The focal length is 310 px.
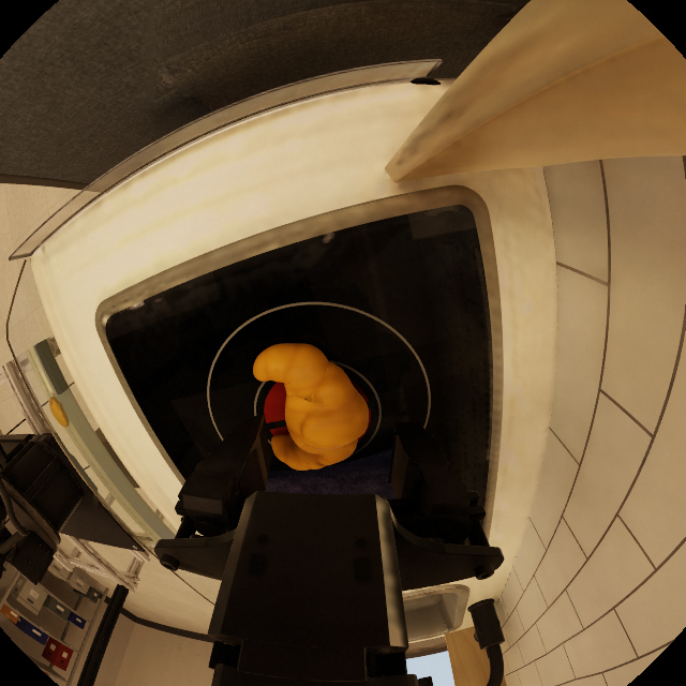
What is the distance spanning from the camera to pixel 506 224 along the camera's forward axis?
0.112 meters

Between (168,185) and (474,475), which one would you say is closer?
(168,185)

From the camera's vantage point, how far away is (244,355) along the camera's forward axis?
0.127 m

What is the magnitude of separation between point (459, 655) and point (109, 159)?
845mm

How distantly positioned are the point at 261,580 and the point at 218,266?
4.27 inches

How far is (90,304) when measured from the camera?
0.120m

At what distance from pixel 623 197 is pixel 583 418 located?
104 millimetres

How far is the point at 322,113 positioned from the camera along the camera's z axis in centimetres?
9.5

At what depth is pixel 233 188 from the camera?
0.106 meters

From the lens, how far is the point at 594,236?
3.37 inches

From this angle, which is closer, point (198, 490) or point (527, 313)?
point (198, 490)

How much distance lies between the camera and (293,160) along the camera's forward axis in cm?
10.2

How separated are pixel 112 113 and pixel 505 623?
2.349ft

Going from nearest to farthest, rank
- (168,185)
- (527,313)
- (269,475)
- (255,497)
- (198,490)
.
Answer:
1. (255,497)
2. (198,490)
3. (168,185)
4. (527,313)
5. (269,475)

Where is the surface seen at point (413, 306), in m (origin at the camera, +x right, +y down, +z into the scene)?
(0.028, -0.015, 0.120)

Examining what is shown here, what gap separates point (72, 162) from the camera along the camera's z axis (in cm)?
20.5

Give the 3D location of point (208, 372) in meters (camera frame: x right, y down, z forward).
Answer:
(-0.061, 0.013, 0.130)

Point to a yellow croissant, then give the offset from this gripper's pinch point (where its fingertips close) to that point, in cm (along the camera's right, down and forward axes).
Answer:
[323, 417], offset (-0.2, -1.3, -1.3)
